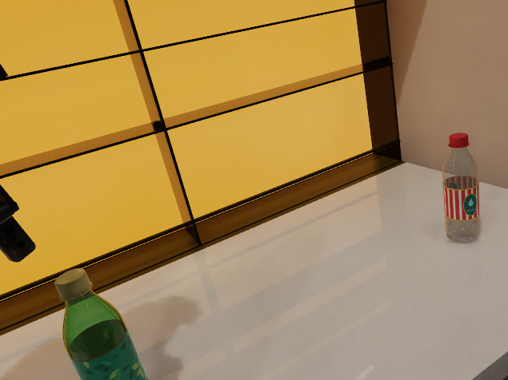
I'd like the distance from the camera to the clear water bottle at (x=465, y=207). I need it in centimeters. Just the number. 70.4
